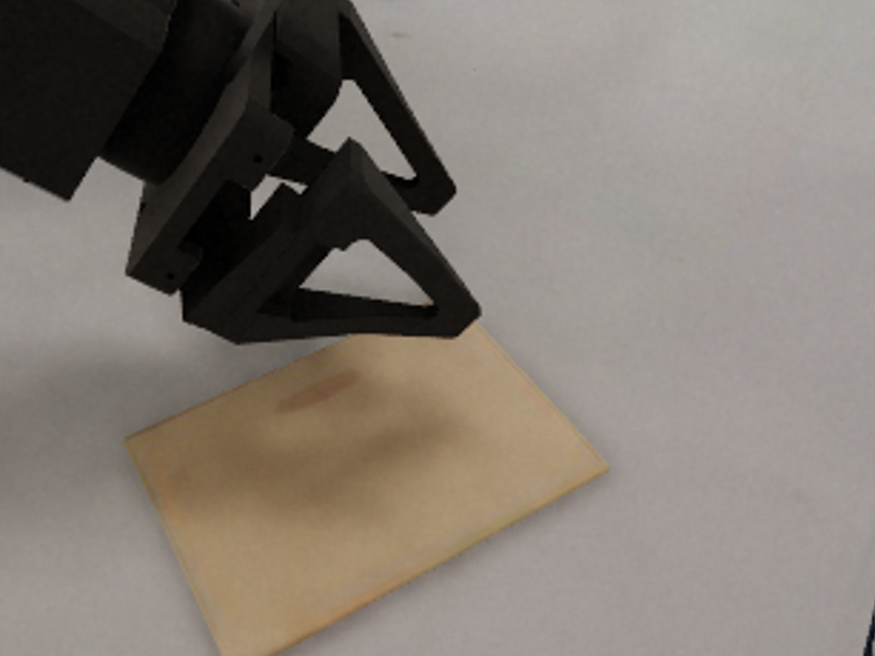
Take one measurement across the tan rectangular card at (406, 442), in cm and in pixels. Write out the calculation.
True span: about 14.1 cm
Endpoints: (176, 558), (532, 380)
Span in the image = sqrt((532 - 176)^2 + (558 - 380)^2) = 398 px
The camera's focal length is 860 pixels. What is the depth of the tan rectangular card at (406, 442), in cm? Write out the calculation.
Distance from the camera = focal length * true span / span in the image = 860 * 14.1 / 398 = 30.5 cm
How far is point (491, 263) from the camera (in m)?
0.370
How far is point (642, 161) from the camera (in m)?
0.413
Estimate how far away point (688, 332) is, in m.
0.341
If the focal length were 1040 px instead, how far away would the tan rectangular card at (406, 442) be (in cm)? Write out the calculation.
Distance from the camera = focal length * true span / span in the image = 1040 * 14.1 / 398 = 36.8 cm
